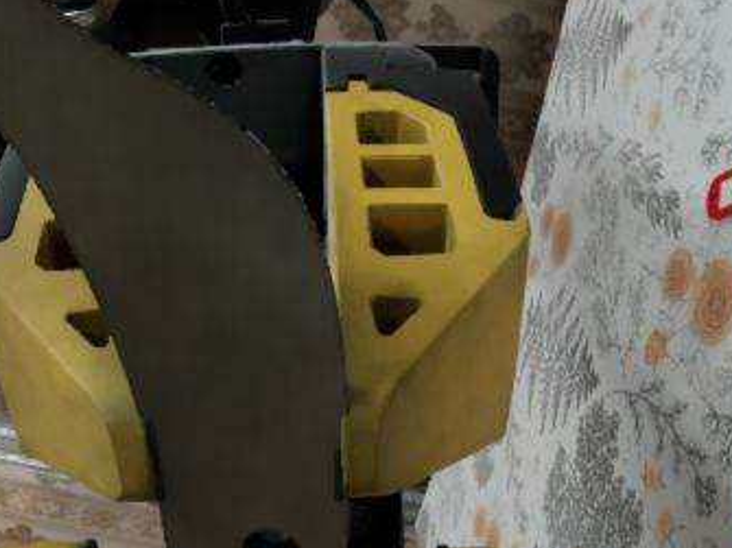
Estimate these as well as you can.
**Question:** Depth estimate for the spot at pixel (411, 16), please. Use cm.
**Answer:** around 64.4 centimetres

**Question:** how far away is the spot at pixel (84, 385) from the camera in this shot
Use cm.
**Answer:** around 7.1 centimetres

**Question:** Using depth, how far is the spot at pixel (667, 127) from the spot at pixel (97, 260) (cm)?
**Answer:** around 38.1 centimetres

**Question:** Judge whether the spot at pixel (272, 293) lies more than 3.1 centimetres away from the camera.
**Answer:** yep

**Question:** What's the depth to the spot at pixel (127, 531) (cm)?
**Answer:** around 73.8 centimetres

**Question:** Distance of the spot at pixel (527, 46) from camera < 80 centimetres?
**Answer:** yep

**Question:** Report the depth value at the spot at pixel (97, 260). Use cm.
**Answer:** around 6.3 centimetres

